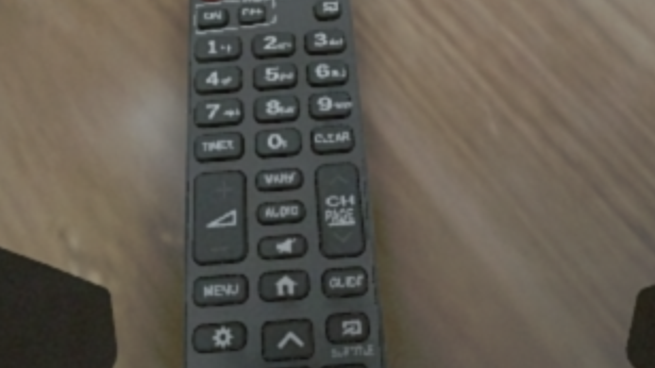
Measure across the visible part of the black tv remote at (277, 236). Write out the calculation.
True size ~ 4.3 cm
Opposite edges: (185, 236), (374, 236)
Size in the image = 374 - 185 = 189 px
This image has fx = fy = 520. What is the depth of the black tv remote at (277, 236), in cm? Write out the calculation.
Distance from the camera = focal length * true size / size in the image = 520 * 4.3 / 189 = 11.8 cm
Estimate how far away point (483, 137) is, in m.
0.14
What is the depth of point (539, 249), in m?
0.13
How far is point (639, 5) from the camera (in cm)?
15.1
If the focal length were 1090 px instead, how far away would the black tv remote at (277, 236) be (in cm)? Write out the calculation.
Distance from the camera = focal length * true size / size in the image = 1090 * 4.3 / 189 = 24.8 cm
